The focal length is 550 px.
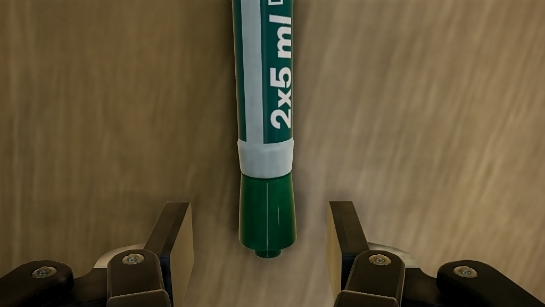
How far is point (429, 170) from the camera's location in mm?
181

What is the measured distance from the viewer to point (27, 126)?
180 millimetres

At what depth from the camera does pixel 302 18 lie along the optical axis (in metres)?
0.167

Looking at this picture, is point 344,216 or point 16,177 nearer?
point 344,216

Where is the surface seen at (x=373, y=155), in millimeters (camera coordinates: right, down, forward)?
(33, 1, 180)

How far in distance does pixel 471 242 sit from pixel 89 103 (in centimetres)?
13.5

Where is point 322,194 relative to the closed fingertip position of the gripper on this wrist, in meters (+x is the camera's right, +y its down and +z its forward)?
(0.021, -0.010, 0.007)

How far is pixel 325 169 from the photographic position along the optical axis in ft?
0.596

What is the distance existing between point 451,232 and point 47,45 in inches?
5.70

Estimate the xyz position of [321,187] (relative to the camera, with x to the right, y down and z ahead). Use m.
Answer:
(0.016, 0.011, 0.184)

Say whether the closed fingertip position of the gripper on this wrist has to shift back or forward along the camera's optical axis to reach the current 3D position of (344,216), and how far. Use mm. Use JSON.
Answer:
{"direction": "back", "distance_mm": 19}

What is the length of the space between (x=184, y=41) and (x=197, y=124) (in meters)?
0.027

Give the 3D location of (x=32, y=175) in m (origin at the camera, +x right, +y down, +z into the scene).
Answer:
(-0.081, 0.007, 0.186)

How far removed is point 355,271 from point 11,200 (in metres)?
0.126

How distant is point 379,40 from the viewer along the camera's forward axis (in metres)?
0.168

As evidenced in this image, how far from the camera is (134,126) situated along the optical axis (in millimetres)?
179

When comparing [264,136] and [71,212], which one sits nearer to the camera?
[264,136]

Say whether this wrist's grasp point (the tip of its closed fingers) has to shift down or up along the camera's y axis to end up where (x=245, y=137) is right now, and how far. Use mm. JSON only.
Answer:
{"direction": "up", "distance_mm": 29}

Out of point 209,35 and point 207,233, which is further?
point 207,233

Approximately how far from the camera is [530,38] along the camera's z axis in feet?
0.547

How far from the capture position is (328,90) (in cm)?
17.4

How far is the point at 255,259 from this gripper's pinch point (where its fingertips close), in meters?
0.020

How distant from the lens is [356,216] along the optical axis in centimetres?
15.9

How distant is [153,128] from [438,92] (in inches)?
3.61

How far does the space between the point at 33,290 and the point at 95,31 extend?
0.086 metres
